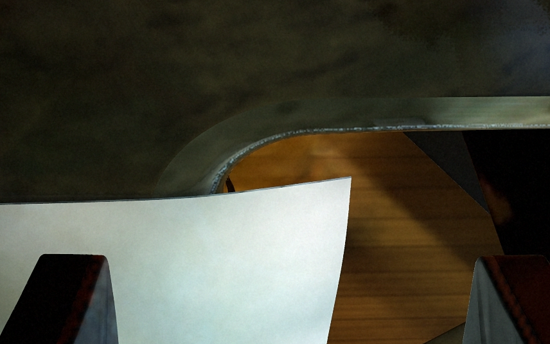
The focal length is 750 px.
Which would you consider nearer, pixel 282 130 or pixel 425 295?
pixel 282 130

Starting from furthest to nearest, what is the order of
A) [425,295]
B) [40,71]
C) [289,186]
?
[425,295], [289,186], [40,71]

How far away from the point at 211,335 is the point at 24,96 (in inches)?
4.32

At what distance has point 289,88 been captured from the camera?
0.19 m

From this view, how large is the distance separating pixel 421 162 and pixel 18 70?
1297 millimetres

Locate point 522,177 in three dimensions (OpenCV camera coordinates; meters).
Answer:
(0.179, 0.004, 0.543)

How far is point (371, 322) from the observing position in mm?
1759

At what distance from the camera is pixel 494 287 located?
0.07 m

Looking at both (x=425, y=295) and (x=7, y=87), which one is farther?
(x=425, y=295)

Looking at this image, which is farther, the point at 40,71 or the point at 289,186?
the point at 289,186

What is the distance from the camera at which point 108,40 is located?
0.579 ft

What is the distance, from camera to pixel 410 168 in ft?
4.72

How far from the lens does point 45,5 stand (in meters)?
0.17

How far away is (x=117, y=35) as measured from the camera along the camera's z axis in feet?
0.58

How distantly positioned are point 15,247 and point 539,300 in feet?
0.59

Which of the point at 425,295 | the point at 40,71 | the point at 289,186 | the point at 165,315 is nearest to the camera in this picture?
the point at 40,71

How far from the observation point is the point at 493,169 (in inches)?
22.38

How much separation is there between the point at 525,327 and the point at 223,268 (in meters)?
0.17

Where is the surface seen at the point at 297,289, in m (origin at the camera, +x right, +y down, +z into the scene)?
(0.007, 0.039, 0.249)

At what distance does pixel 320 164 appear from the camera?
4.672 ft

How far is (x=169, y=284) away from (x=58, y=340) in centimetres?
17.2

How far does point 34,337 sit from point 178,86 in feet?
0.42

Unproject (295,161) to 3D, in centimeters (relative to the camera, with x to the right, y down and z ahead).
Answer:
(4.0, -1.9, 141.6)
